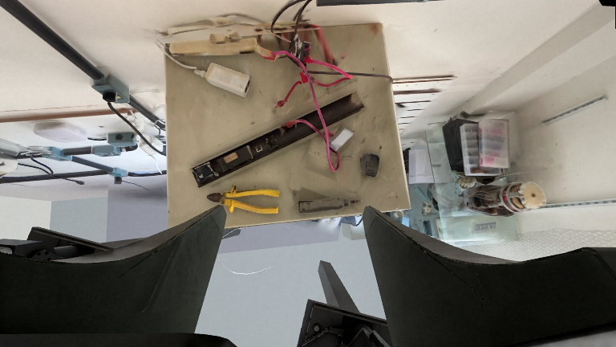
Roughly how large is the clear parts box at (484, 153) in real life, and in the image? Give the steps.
Real size ≈ 24.3 cm
Edges: (484, 119), (484, 175)
Size in the image = 175 − 119 = 56 px
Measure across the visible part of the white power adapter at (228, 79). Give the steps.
Real size ≈ 12.0 cm
Edges: (201, 70), (249, 87)
Size in the image = √((249 − 201)² + (87 − 70)²) = 51 px
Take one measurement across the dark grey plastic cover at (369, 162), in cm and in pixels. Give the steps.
Real size ≈ 5.8 cm
Edges: (369, 152), (369, 176)
Size in the image = 176 − 152 = 24 px
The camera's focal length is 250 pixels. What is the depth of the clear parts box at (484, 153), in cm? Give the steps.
Depth = focal length × real size ÷ size in the image = 250 × 24.3 ÷ 56 = 108.5 cm
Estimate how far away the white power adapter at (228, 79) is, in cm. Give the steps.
Depth = focal length × real size ÷ size in the image = 250 × 12.0 ÷ 51 = 58.8 cm
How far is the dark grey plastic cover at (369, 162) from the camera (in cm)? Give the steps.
Depth = focal length × real size ÷ size in the image = 250 × 5.8 ÷ 24 = 60.4 cm
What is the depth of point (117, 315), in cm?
6.6
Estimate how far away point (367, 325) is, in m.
0.49
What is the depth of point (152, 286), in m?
0.08
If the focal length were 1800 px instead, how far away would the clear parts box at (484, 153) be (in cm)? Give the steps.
Depth = focal length × real size ÷ size in the image = 1800 × 24.3 ÷ 56 = 781.1 cm
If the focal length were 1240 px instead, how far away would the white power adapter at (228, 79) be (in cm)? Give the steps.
Depth = focal length × real size ÷ size in the image = 1240 × 12.0 ÷ 51 = 291.8 cm
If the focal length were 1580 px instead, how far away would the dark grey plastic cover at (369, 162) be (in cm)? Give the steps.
Depth = focal length × real size ÷ size in the image = 1580 × 5.8 ÷ 24 = 381.8 cm
